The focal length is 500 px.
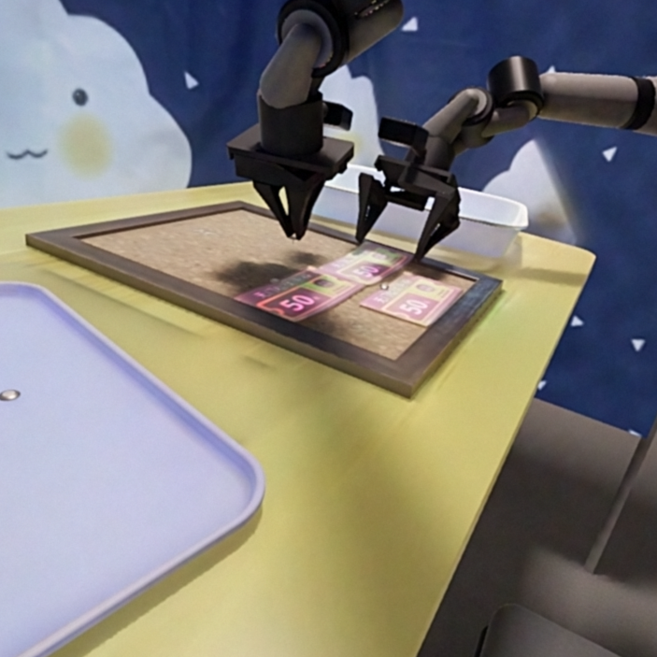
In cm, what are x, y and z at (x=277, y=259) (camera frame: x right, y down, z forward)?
(-5.0, -7.9, 56.4)

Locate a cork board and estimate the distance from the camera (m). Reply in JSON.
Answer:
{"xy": [238, 257], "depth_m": 0.554}

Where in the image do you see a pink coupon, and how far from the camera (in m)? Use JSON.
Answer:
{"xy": [434, 299], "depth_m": 0.510}

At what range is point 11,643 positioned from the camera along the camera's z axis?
196 millimetres

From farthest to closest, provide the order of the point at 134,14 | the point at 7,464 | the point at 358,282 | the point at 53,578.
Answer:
the point at 134,14 > the point at 358,282 > the point at 7,464 > the point at 53,578

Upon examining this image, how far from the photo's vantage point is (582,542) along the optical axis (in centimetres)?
121.3

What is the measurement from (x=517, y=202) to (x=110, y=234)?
683mm

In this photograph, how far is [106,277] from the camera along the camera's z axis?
1.577 ft

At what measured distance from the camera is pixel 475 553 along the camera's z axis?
1.163 meters

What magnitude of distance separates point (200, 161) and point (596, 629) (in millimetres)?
1196

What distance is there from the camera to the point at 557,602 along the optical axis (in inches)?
41.91

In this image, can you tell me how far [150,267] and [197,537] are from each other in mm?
303

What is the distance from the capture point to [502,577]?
1.112m

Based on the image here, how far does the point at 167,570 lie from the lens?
0.699 ft

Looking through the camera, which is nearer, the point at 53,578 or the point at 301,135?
the point at 53,578

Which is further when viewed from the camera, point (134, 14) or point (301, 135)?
point (134, 14)

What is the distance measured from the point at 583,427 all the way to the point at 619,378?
2.802ft

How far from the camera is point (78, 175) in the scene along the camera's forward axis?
2.344ft

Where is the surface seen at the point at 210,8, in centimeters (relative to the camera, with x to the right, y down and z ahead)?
(-17.3, -49.6, 77.7)
